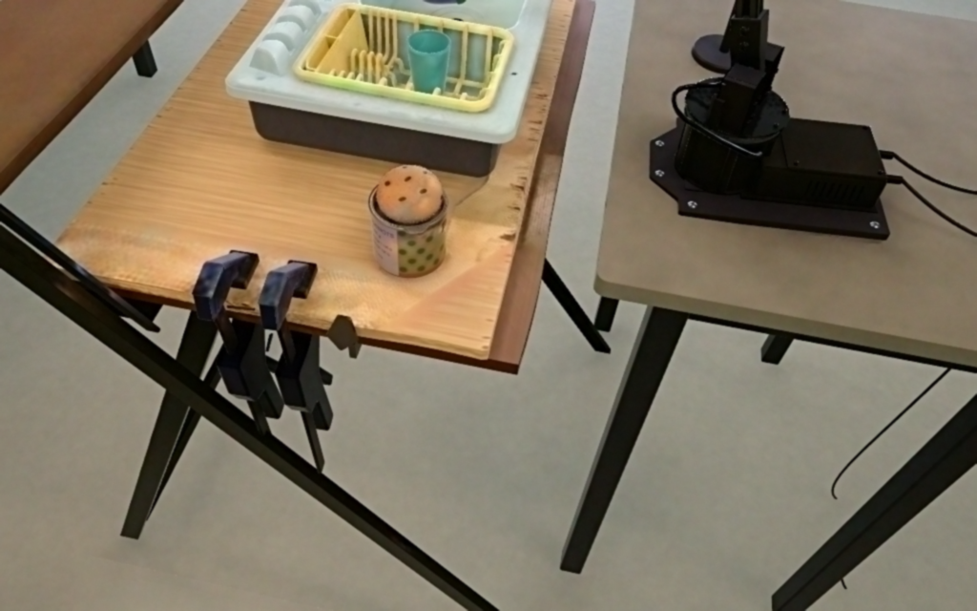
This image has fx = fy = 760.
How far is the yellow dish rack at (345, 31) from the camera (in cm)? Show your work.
True span ≈ 18.4 cm
Edge pixels: (311, 39), (503, 73)
Apparent span = √((503 − 311)² + (73 − 39)²) = 195 px
Depth = focal length × true span ÷ apparent span = 760 × 18.4 ÷ 195 = 71.7 cm
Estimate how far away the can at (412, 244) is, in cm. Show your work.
True span ≈ 6.1 cm
Edge pixels: (373, 245), (446, 244)
Apparent span = √((446 − 373)² + (245 − 244)²) = 73 px
Depth = focal length × true span ÷ apparent span = 760 × 6.1 ÷ 73 = 63.5 cm
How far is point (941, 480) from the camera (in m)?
0.85
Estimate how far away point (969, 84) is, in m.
0.93
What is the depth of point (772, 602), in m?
1.24
